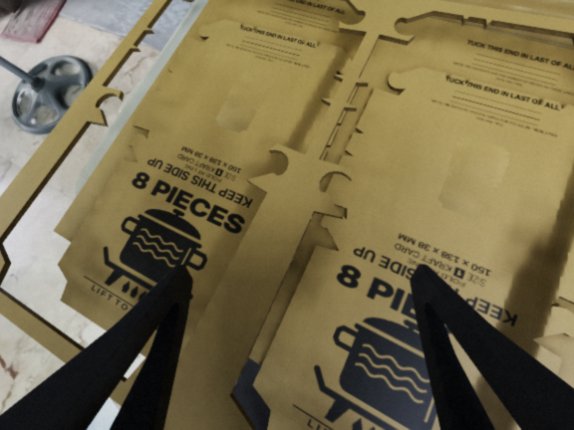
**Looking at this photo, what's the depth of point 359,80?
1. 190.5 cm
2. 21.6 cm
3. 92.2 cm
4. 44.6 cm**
2

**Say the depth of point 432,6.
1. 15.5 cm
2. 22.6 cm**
2

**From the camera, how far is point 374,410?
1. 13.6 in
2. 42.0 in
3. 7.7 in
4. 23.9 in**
3

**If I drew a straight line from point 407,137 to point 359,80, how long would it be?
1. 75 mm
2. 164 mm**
1

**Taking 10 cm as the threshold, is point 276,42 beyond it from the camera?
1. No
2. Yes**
2

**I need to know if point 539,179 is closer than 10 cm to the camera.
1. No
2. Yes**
1

